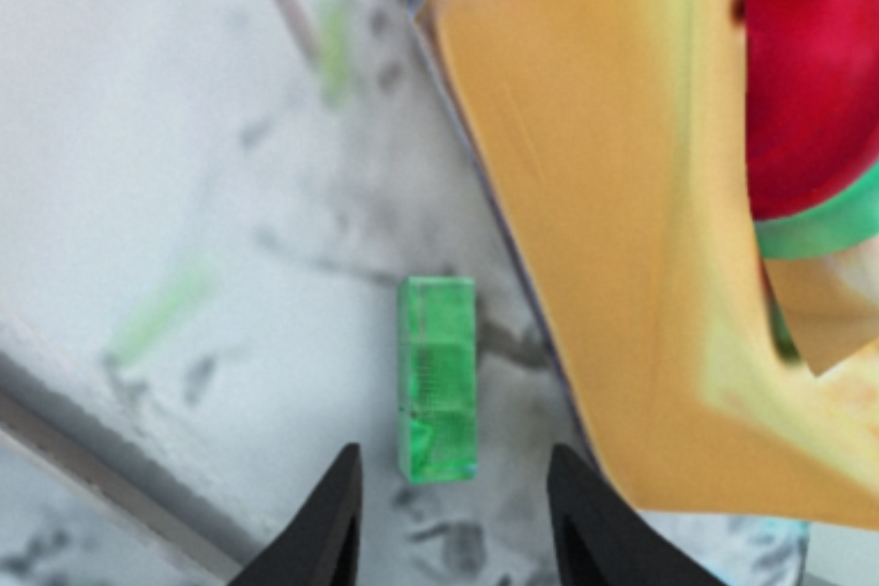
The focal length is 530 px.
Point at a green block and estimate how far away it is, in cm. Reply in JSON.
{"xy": [425, 370], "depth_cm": 15.5}
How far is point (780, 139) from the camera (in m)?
0.12
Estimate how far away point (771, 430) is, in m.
0.12
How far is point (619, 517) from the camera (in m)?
0.09
